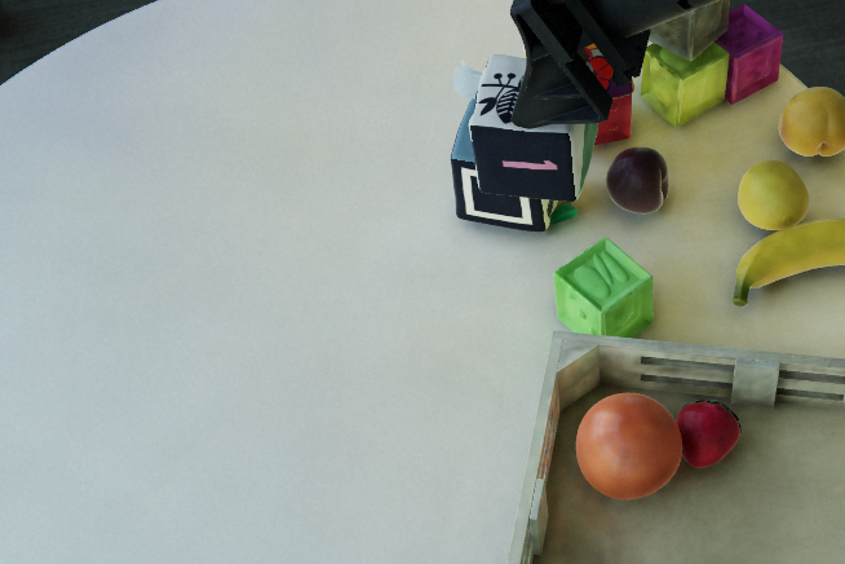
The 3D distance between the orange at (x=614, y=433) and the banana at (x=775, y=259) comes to 23.0 centimetres.
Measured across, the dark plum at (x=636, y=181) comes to 5.3 centimetres.
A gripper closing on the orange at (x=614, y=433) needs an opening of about 7.2 centimetres.
